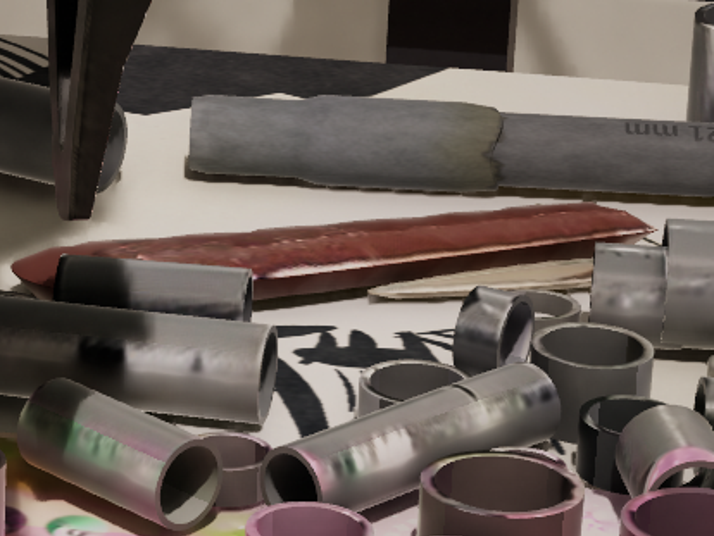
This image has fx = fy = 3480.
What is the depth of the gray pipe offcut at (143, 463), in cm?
80.1
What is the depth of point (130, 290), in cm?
84.8
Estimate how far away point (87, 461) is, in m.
0.777
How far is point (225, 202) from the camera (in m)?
0.975
